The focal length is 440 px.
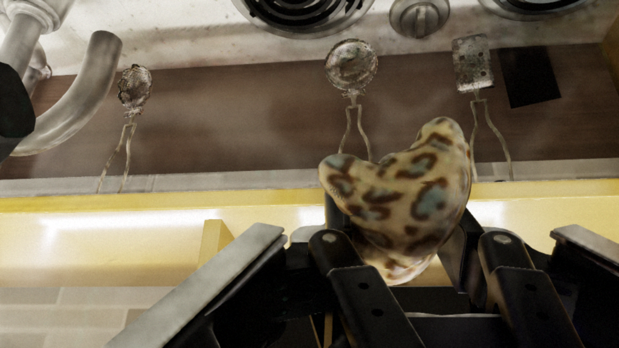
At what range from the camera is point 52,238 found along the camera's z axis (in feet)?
0.817

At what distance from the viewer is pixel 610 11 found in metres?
0.398

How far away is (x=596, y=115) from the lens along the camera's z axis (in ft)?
1.279

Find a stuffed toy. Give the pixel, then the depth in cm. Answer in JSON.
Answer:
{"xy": [413, 190], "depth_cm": 12.5}

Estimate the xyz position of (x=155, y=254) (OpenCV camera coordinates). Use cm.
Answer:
(-9.3, 4.8, 26.7)

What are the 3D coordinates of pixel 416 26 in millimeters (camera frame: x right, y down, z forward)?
(95, -130, 392)

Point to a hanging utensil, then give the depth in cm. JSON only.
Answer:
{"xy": [346, 60], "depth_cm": 37.5}

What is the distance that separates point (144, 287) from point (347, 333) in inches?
11.10

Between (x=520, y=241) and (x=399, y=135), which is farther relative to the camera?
(x=399, y=135)

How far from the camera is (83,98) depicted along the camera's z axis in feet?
0.853

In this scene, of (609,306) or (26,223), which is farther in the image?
(26,223)

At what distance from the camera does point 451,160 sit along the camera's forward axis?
5.25 inches

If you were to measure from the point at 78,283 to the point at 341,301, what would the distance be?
0.299 m

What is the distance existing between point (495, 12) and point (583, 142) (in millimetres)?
135

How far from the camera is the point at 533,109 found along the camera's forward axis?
40.1 cm

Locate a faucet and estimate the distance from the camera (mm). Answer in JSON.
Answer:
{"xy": [86, 101], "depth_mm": 261}

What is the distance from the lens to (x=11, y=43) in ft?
1.017

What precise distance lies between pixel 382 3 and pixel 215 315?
0.365m

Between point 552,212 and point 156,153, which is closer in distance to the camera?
point 552,212

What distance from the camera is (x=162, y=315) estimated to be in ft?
0.285

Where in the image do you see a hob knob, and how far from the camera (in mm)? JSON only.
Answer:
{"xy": [426, 17], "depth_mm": 395}
